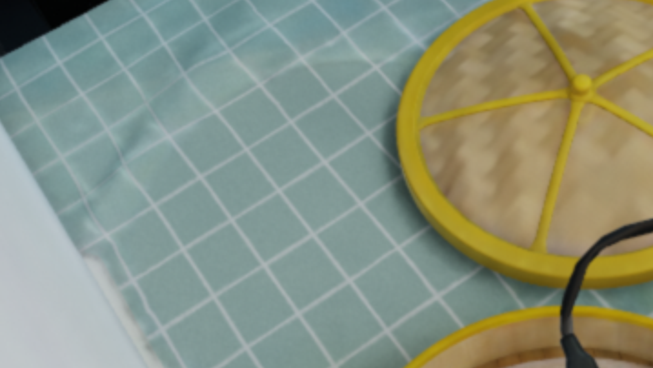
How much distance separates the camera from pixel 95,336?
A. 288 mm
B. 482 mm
B
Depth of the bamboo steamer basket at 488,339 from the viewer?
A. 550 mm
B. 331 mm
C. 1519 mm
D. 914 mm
A
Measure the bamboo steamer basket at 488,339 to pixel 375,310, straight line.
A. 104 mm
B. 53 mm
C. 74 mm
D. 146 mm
A
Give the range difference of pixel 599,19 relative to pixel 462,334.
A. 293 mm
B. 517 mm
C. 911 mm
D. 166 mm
D
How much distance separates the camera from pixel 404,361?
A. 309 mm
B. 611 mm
B
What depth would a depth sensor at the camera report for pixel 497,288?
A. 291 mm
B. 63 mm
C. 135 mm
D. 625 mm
D
